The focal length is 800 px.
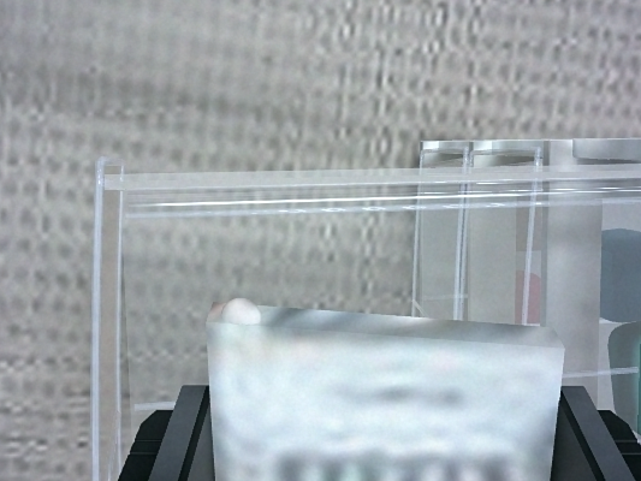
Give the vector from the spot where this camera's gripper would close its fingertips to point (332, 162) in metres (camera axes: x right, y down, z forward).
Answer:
(-0.008, -0.072, 0.166)

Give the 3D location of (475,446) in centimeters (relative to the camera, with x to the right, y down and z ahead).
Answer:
(3.2, 4.2, 16.2)

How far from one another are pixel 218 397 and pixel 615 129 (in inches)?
10.39

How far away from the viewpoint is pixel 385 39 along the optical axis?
1.098 ft

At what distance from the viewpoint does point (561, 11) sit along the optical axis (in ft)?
1.137

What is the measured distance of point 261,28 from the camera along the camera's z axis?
1.070 ft

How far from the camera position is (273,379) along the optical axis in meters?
0.158

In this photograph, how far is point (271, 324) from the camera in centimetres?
15.5

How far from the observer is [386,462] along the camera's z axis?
16.4 centimetres

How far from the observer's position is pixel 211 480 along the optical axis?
16.1 cm

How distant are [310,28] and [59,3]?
9.9 centimetres

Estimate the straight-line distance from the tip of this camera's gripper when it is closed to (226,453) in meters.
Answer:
0.033

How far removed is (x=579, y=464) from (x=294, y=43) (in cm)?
22.9

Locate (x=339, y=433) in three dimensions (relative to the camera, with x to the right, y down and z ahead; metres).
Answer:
(0.004, 0.039, 0.162)

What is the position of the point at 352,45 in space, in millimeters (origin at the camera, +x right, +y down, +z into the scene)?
(14, -82, 333)

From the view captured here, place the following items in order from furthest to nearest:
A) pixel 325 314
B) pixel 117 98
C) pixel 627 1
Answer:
pixel 627 1
pixel 117 98
pixel 325 314

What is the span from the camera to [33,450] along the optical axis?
33.0cm

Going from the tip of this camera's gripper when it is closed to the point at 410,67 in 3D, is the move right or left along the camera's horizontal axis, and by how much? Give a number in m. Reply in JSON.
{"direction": "right", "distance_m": 0.025}

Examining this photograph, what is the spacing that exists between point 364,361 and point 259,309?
0.076 ft

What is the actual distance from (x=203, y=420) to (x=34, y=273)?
0.193m

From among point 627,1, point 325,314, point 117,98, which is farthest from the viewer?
point 627,1

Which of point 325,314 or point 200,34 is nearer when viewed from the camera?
point 325,314

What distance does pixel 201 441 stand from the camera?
0.492 ft

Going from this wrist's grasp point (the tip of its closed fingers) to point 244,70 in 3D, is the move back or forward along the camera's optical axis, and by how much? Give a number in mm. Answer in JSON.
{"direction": "forward", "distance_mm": 156}

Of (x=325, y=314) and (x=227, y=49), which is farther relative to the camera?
(x=227, y=49)

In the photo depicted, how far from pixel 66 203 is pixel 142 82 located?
0.057 meters
